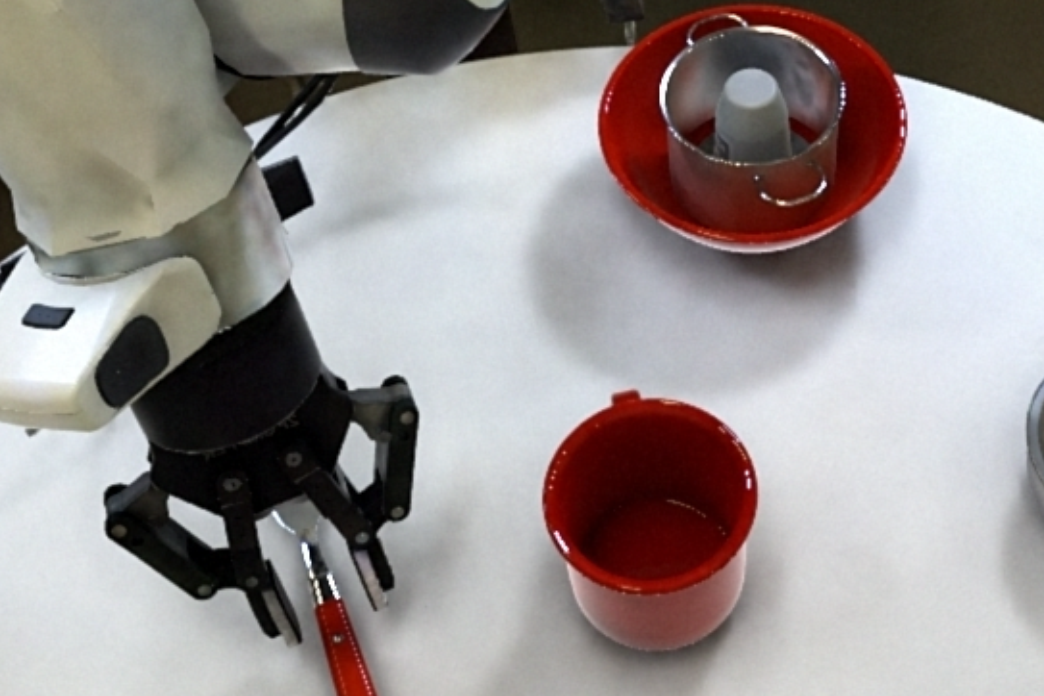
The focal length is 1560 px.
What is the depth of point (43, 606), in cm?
72.4
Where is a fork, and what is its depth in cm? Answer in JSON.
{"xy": [335, 627], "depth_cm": 70.3}
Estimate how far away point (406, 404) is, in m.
0.651
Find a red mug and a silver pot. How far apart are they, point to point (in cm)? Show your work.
Red mug: pixel (641, 470), depth: about 72.7 cm
Silver pot: pixel (806, 183), depth: about 80.5 cm
Offset across the image: about 15.8 cm
Depth offset = 80.5 - 72.7 = 7.8 cm
Total distance = sqrt(offset across the image^2 + depth offset^2) = sqrt(15.8^2 + 7.8^2) = 17.6 cm
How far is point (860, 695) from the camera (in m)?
0.692
